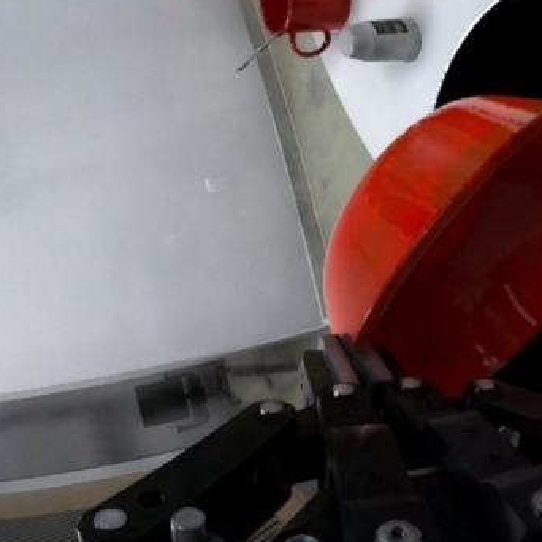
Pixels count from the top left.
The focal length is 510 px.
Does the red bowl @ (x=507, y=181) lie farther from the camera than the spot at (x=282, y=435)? yes
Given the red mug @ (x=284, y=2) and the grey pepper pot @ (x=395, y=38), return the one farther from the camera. red mug
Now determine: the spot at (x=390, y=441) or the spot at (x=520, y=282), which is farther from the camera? spot at (x=520, y=282)
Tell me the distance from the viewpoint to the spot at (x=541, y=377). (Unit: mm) 300
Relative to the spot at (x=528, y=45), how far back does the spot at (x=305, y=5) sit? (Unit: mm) 224
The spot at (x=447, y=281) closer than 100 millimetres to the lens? no
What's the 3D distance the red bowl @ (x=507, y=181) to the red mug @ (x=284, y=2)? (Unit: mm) 438
